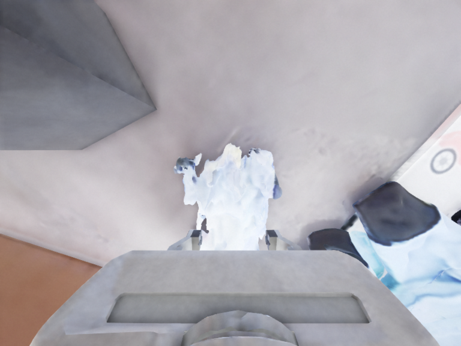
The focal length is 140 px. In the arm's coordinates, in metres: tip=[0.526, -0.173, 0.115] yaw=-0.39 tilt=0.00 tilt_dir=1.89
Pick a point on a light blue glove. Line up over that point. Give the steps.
Light blue glove: at (239, 211)
Spot straight below the gripper: (233, 222)
Offset right in the picture ≈ 0.008 m
Offset up in the picture ≈ 0.022 m
Picture right, in the arm's axes = (cos(yaw), sin(yaw)) = (cos(-0.39), sin(-0.39)) = (0.925, -0.380)
Picture up, in the arm's axes = (-sin(yaw), cos(yaw)) = (0.380, 0.925)
Move = offset right · picture right + offset up · picture up = 0.008 · (0.925, -0.380) + 0.022 · (0.380, 0.925) = (0.016, 0.017) m
New position = tip + move = (0.526, -0.173) + (0.016, 0.017) = (0.542, -0.156) m
Length of the move = √(0.016² + 0.017²) = 0.023 m
Lined up to begin with (within 0.02 m)? 0.023 ≥ 0.02, so no
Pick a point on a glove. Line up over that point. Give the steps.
Glove: at (404, 235)
Spot straight below the gripper: (233, 222)
Offset right in the picture ≈ 0.231 m
Offset up in the picture ≈ -0.011 m
Picture right, in the arm's axes = (cos(yaw), sin(yaw)) = (cos(-0.39), sin(-0.39)) = (0.925, -0.380)
Picture up, in the arm's axes = (-sin(yaw), cos(yaw)) = (0.380, 0.925)
Move = offset right · picture right + offset up · picture up = 0.231 · (0.925, -0.380) + (-0.011) · (0.380, 0.925) = (0.209, -0.098) m
New position = tip + move = (0.526, -0.173) + (0.209, -0.098) = (0.735, -0.271) m
Length of the move = √(0.209² + (-0.098)²) = 0.231 m
Lined up to begin with (within 0.02 m)? 0.231 ≥ 0.02, so no
